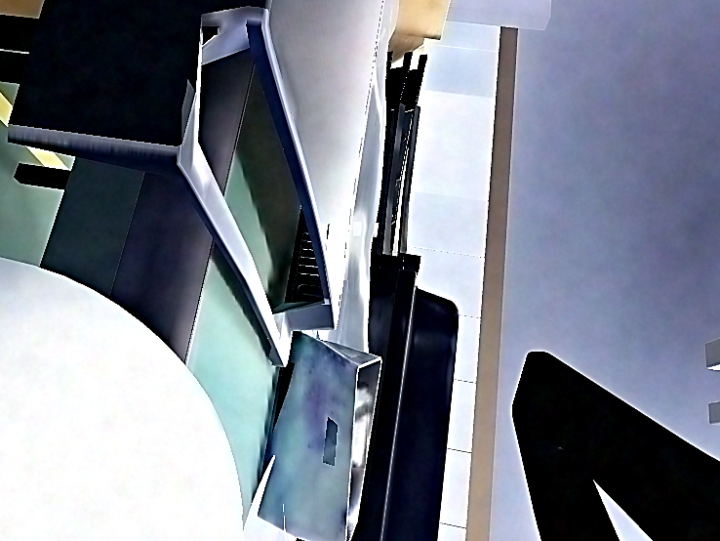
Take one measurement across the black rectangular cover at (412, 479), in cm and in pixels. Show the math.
Actual span ≈ 8.1 cm
Opposite edges: (369, 473), (443, 484)
Span in the image = √((443 − 369)² + (484 − 473)²) = 75 px
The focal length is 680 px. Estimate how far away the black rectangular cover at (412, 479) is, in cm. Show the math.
Distance = focal length × actual span / span in the image = 680 × 8.1 / 75 = 73.4 cm
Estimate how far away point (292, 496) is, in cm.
39.6
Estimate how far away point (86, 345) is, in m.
0.170
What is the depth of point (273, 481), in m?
0.406
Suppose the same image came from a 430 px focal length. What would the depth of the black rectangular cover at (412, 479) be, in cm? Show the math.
Distance = focal length × actual span / span in the image = 430 × 8.1 / 75 = 46.4 cm
